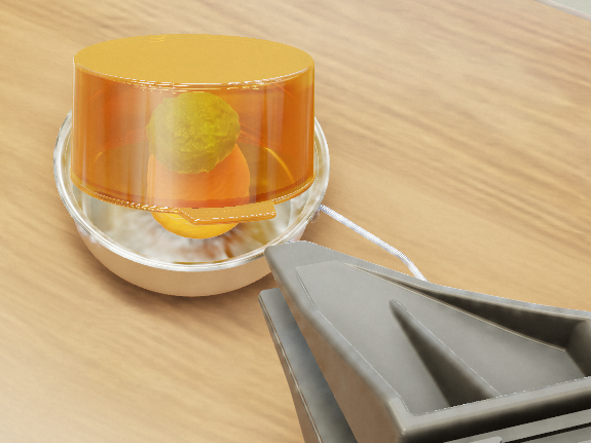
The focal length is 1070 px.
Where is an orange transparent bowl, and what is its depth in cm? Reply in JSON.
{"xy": [148, 148], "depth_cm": 32.4}
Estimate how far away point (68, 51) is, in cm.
44.3
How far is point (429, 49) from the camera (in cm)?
45.3
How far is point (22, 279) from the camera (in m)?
0.372
